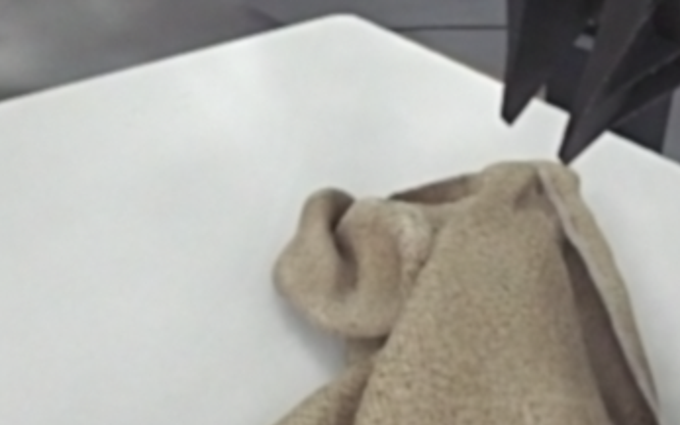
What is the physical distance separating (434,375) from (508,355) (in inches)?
1.33

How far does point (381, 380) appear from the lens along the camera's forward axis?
0.202 m

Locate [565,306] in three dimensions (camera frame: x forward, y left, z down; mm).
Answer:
(231, -114, 48)

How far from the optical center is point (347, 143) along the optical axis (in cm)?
48.1

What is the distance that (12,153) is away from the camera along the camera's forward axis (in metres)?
0.584

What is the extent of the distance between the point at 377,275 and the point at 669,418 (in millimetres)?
167

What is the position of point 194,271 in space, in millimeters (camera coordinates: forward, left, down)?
(393, 88, 35)

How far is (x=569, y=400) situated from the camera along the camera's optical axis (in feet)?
0.630

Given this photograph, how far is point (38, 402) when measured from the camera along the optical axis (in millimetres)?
343

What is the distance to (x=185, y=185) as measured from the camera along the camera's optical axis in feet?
1.578

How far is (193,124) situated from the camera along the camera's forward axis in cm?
56.9

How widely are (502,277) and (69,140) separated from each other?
19.67 inches

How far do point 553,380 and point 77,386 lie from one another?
0.264 meters

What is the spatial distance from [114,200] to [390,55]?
34.2 centimetres

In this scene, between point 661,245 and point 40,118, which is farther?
point 40,118

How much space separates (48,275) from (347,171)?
0.213 m

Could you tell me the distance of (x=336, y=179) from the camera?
441 millimetres

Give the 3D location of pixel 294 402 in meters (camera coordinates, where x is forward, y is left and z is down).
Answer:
(0.296, 0.015, 0.096)

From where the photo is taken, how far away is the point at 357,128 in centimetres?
50.0
